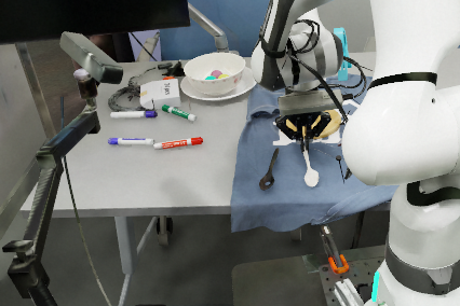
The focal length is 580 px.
<question>Can you tell me whether the white box at (170, 95) or the white plastic spoon at (311, 180) is closer to the camera?</question>
<answer>the white plastic spoon</answer>
<question>Checking: how far is the dark plastic spoon at (268, 174) from my camera right now? Round it.</question>
<answer>4 feet</answer>
<question>Does the width of the white box at (170, 95) exceed 0.15 feet? Answer yes or no.</question>
<answer>yes</answer>
